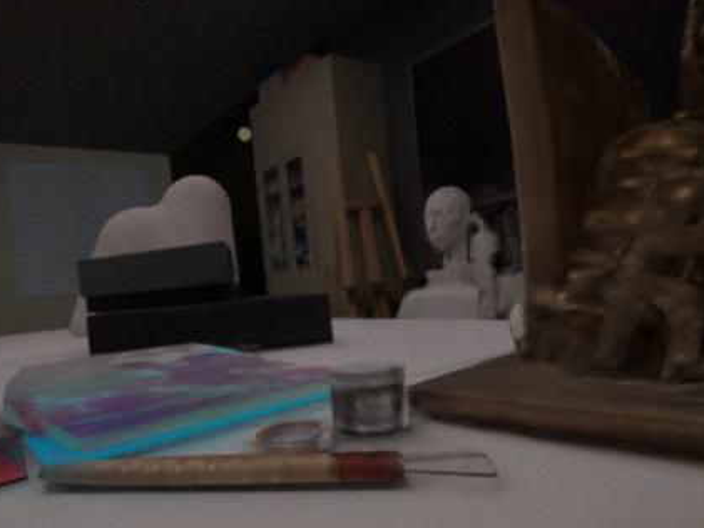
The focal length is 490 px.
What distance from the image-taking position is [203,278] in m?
0.983

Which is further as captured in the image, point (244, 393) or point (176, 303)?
point (176, 303)

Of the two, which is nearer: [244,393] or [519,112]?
[244,393]

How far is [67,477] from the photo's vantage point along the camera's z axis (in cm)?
28.5

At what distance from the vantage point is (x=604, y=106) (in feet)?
2.004

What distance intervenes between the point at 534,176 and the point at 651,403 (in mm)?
238

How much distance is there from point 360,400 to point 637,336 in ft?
0.717

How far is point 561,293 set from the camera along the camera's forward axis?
48.0cm

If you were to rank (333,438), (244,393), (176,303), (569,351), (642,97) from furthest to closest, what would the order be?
(176,303) > (642,97) > (244,393) > (569,351) > (333,438)

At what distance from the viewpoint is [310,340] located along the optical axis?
3.100 ft

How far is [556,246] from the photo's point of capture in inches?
19.06

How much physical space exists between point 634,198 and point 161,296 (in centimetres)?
87.1

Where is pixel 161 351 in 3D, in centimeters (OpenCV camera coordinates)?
(-30.5, 14.0, 73.8)

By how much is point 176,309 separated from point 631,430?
0.737 meters

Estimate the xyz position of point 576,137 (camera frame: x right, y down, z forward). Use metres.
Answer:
(0.221, -0.125, 0.534)

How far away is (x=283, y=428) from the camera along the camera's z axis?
38.1 centimetres

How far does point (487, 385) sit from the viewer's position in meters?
0.412
